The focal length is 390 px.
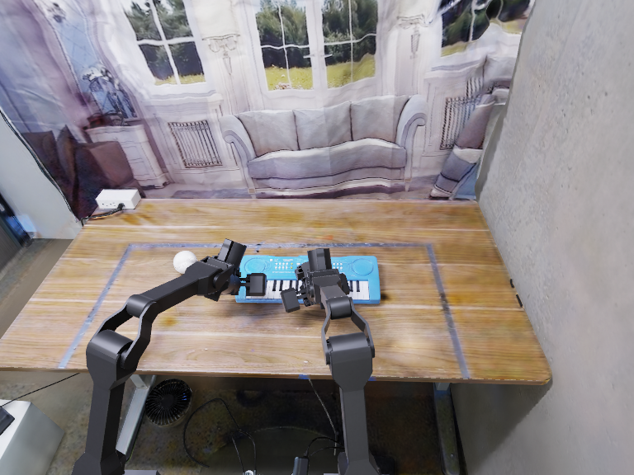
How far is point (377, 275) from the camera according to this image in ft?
3.861

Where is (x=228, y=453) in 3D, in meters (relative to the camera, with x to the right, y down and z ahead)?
(-0.379, 0.922, 1.667)

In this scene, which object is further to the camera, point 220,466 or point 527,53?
point 220,466

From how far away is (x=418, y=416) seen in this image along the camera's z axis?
176.6 cm

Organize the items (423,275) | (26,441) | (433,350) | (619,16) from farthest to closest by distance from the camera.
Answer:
(26,441) → (423,275) → (433,350) → (619,16)

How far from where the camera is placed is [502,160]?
131.5 cm

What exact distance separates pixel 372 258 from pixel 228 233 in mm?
529

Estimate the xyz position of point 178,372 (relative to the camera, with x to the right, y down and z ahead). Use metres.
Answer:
(-0.360, 0.351, 1.015)

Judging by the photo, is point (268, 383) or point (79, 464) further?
point (268, 383)

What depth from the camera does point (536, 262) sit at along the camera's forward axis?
108.1 centimetres

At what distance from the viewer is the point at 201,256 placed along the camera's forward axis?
1.318 meters

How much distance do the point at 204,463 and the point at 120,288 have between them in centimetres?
90.6

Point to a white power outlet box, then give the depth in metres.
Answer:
[119, 203], 1.492 metres

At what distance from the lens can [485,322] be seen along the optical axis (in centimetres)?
110.1

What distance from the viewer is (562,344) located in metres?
0.948

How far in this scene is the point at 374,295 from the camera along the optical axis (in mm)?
1133

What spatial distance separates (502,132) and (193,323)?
3.833 ft

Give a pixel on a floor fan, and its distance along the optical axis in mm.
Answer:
(168,406), 1733 mm

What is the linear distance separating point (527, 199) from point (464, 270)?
11.12 inches
